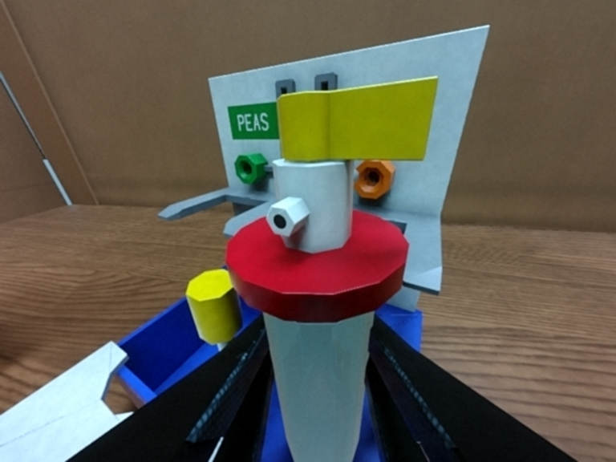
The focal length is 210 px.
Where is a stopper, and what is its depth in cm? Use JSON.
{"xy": [284, 263], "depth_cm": 5.2}
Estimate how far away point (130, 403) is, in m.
0.16
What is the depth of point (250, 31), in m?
0.36
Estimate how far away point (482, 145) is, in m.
0.36
